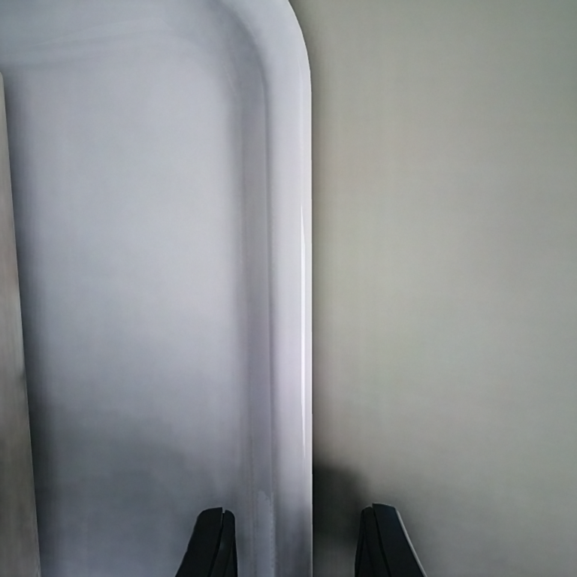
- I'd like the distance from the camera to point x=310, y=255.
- Depth: 9.1 centimetres.
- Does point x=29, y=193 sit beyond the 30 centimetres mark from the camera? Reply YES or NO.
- NO
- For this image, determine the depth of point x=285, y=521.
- Its depth is about 10.0 centimetres.
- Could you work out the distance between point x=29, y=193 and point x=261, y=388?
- About 7.3 centimetres apart.
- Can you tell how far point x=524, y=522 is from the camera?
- Roughly 10.0 centimetres.
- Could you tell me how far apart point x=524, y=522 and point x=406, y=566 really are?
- It's about 3.2 centimetres.
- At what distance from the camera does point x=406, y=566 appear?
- About 8.5 centimetres.
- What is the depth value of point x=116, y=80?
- I'd say 10.5 centimetres.
